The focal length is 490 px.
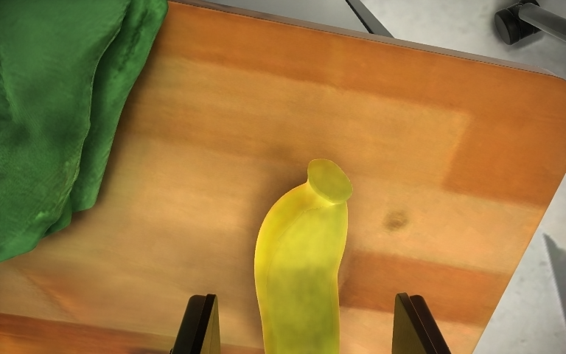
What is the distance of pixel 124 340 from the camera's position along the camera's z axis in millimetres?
210

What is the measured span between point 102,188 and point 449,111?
123mm

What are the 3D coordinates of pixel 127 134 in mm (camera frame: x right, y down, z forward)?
(-53, -14, 165)

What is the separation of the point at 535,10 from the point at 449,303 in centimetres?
54.2

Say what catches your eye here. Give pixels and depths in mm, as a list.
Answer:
- caster wheel [509, 29]: 656 mm
- yellow banana [292, 228]: 148 mm

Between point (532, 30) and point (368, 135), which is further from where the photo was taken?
point (532, 30)

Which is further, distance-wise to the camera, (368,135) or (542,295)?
(542,295)

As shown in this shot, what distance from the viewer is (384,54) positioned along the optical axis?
5.98 inches

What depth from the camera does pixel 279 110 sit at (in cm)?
16.1

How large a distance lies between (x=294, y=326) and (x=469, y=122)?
91 mm

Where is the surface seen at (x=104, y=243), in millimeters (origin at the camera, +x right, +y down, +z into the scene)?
(-68, 25, 186)

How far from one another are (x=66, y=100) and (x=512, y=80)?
13.6 cm

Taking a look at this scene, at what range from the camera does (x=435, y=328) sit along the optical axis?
0.380ft

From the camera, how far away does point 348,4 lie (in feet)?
1.094

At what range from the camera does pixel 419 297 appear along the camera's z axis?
5.08 inches

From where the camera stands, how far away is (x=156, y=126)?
16.4 cm

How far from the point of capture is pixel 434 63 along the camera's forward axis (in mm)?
153

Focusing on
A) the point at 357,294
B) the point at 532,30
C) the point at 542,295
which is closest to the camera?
the point at 357,294
